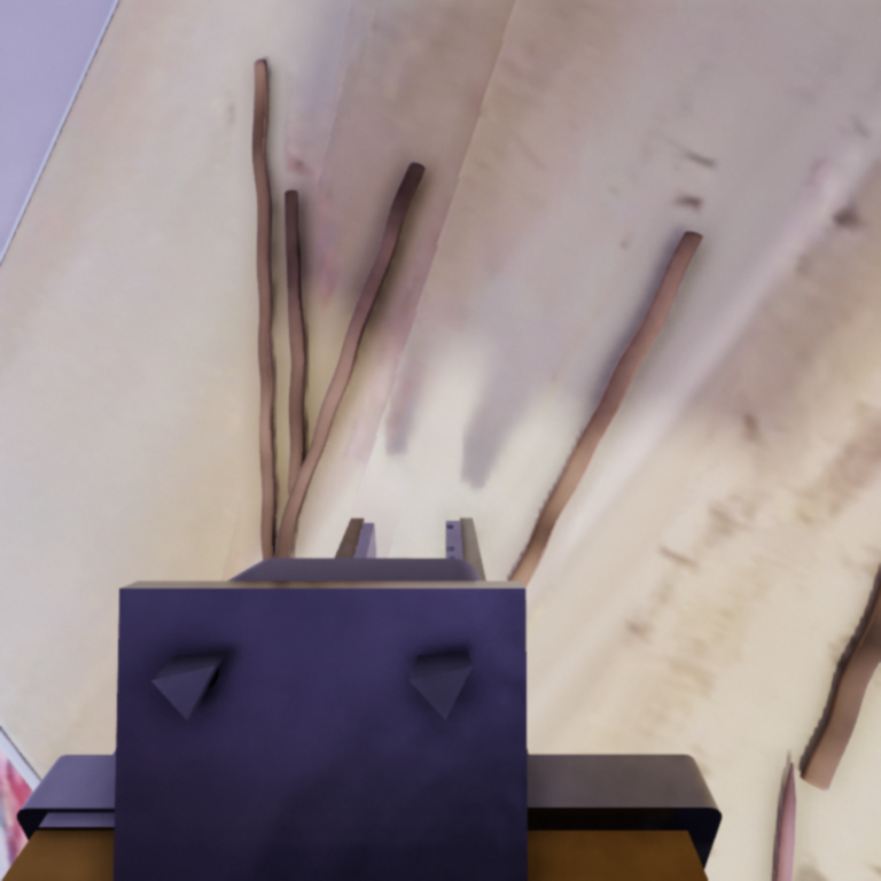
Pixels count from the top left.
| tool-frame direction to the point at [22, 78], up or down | Up |
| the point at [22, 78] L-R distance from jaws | Left: 0.17 m |
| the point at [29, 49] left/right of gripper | Left |
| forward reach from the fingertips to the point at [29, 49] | 0.13 m |
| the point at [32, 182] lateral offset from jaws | Left: 0.18 m |
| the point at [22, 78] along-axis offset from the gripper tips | 0.13 m |
